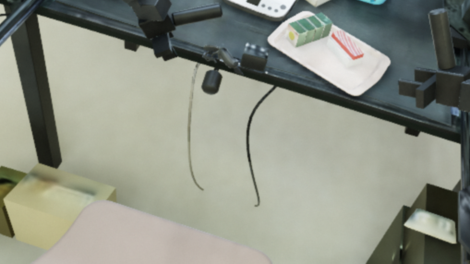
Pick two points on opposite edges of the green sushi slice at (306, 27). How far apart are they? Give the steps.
Real size ≈ 5.0 cm
Edge pixels: (304, 18), (311, 42)
Size in the image = √((311 - 304)² + (42 - 18)²) = 25 px
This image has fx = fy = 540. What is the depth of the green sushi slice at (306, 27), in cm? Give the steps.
Depth = focal length × real size / size in the image = 540 × 5.0 / 25 = 108.0 cm
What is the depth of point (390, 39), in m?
1.142
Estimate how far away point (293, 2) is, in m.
1.128
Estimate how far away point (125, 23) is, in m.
1.055
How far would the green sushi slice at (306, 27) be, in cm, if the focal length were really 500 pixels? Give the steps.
Depth = focal length × real size / size in the image = 500 × 5.0 / 25 = 100.0 cm
